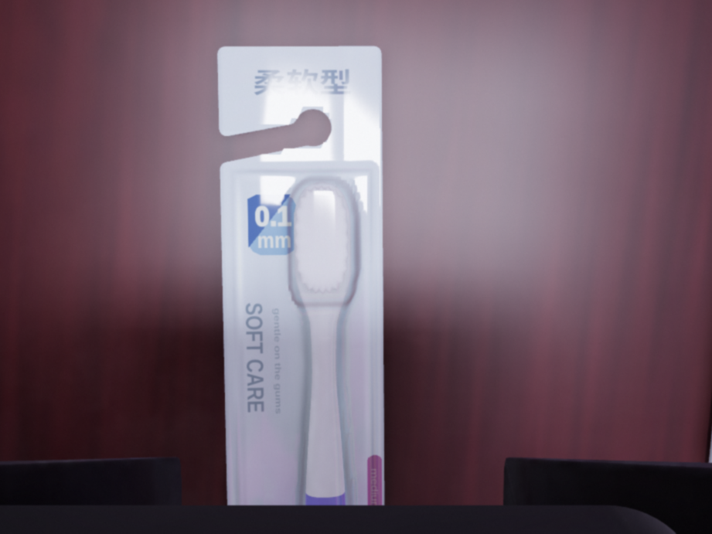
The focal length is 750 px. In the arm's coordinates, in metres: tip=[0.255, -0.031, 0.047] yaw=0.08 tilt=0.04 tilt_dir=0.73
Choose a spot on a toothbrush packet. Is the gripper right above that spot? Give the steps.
Toothbrush packet: at (287, 263)
Spot straight below the gripper: (337, 390)
Gap right in the picture ≈ -0.013 m
Gap up in the picture ≈ 0.031 m
Picture right, in the arm's axes = (cos(yaw), sin(yaw)) = (cos(0.08), sin(0.08)) = (0.997, 0.080)
Picture up, in the arm's axes = (-sin(yaw), cos(yaw)) = (-0.080, 0.997)
Move = gap right × picture right + gap up × picture up = -0.013 × (0.997, 0.080) + 0.031 × (-0.080, 0.997) = (-0.015, 0.030) m
Target = tip + move = (0.255, -0.031) + (-0.015, 0.030) = (0.240, -0.001) m
Distance to move = √((-0.015)² + 0.030²) = 0.034 m
Lined up (within 0.02 m)? 0.034 ≥ 0.02, so no
